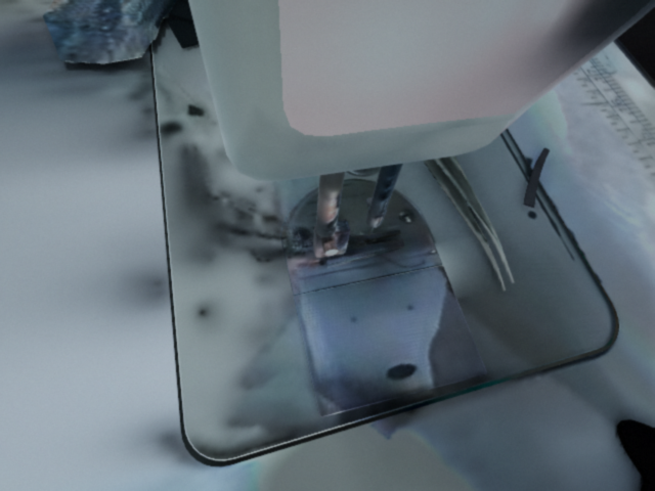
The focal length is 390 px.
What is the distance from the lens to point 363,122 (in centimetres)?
5.9

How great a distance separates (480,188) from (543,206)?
0.098 feet

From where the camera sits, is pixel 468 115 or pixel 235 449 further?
pixel 235 449

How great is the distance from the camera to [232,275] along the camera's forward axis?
0.517 feet

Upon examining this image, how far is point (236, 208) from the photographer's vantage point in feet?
0.565

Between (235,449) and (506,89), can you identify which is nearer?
(506,89)

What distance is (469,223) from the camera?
0.172 m

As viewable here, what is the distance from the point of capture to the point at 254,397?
0.137 m

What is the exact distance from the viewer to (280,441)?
5.17 inches

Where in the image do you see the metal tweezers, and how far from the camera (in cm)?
(444, 169), 17.5 cm

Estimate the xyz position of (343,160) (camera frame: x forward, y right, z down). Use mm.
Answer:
(75, 3, -16)

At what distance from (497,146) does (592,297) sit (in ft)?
0.272

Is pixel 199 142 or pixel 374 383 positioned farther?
pixel 199 142

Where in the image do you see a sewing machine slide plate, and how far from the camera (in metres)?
(416, 308), 0.155 metres

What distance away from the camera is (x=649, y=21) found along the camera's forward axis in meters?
1.573

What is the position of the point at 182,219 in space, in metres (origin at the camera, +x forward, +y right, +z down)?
(0.168, -0.062, -0.011)

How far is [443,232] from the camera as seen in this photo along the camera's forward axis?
173mm

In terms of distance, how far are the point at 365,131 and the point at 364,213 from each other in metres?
0.114

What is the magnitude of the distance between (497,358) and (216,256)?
0.117 meters
